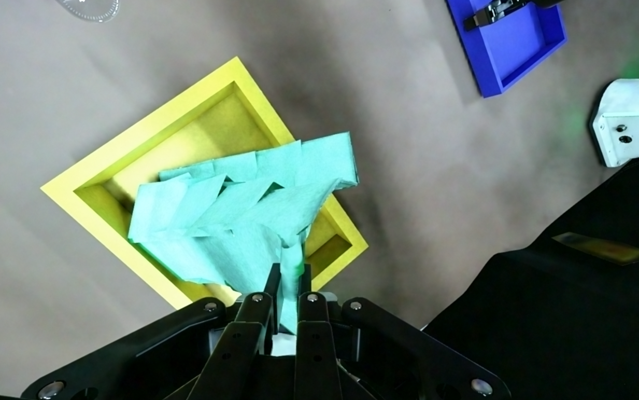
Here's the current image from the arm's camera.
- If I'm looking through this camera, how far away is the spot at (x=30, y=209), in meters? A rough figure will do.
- The range from the camera to the spot at (x=30, y=209) is 0.37 meters.
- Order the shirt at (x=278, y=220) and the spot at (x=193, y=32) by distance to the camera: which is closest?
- Measured from the camera, the closer of the shirt at (x=278, y=220) and the spot at (x=193, y=32) is the shirt at (x=278, y=220).
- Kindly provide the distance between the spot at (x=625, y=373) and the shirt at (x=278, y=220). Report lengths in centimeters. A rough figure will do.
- A string stretched from the spot at (x=625, y=373) to the shirt at (x=278, y=220) would measure 60 centimeters.
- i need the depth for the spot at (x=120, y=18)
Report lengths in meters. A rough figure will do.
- The spot at (x=120, y=18) lies at roughly 0.37 meters from the camera.
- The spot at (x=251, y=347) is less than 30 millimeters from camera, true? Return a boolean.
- false
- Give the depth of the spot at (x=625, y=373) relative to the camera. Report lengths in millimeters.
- The distance between the lens and the spot at (x=625, y=373) is 413 millimeters.
